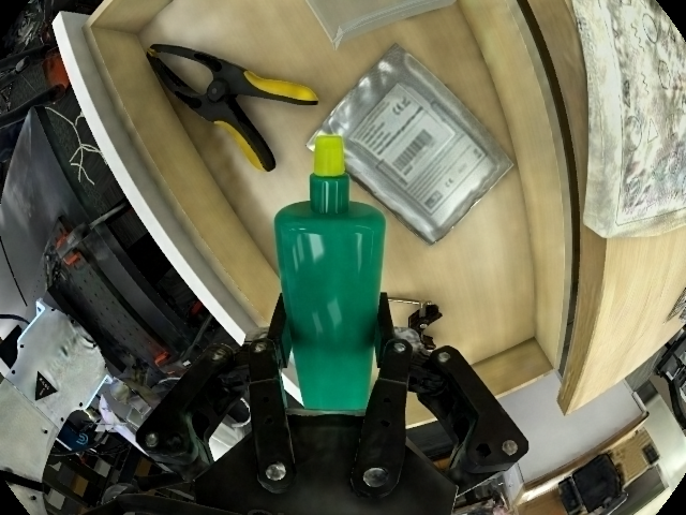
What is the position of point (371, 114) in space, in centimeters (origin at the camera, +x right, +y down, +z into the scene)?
(2.7, -13.7, 24.3)

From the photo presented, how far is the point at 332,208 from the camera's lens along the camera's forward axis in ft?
0.340

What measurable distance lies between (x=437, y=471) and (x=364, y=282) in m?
0.076

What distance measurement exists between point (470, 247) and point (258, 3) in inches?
14.68

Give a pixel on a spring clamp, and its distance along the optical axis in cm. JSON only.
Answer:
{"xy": [212, 105], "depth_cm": 22.2}

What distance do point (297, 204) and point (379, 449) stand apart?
0.318ft

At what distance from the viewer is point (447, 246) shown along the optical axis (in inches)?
12.87

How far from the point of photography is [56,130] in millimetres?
796

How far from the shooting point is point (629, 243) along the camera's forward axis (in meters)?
0.156

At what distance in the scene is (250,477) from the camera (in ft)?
0.204

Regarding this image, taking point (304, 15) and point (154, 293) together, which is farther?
point (154, 293)

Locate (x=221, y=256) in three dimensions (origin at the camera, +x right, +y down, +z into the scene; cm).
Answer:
(-11.9, -0.1, 25.6)

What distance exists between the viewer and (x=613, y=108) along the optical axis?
10.4 cm

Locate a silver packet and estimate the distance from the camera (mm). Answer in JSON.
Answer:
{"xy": [399, 108], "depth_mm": 240}

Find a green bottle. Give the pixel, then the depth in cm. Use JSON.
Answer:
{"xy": [330, 227], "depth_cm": 10.1}

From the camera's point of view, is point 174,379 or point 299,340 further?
point 174,379

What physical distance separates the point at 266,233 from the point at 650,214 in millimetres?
409

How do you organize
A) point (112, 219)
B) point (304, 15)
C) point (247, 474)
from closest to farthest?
point (247, 474), point (304, 15), point (112, 219)

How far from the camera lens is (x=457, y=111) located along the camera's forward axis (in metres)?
0.240

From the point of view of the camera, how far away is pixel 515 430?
0.070 metres
